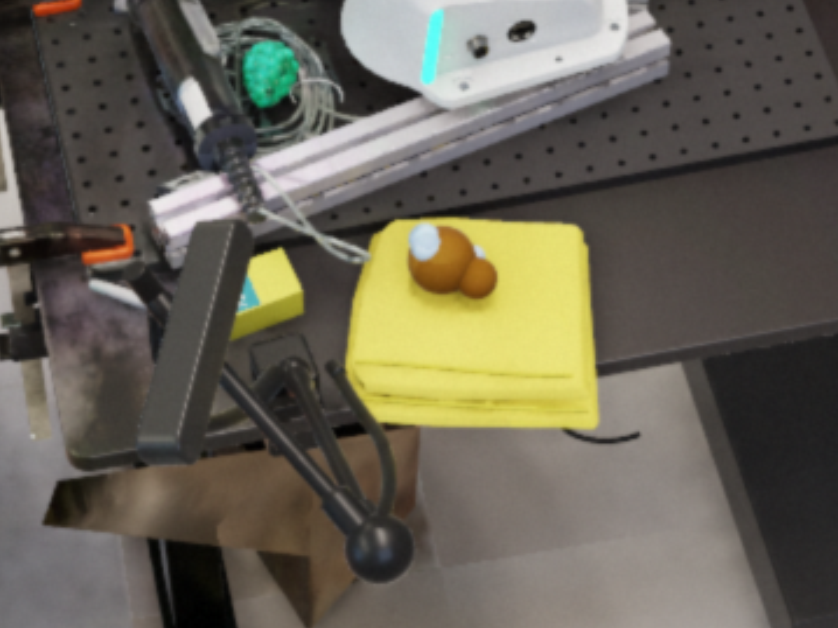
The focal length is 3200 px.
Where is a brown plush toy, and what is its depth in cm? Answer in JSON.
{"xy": [454, 262], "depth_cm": 236.1}
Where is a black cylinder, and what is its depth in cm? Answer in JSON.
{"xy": [178, 47], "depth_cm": 248.1}
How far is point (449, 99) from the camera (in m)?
2.447
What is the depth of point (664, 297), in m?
2.429
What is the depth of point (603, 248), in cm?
245.7
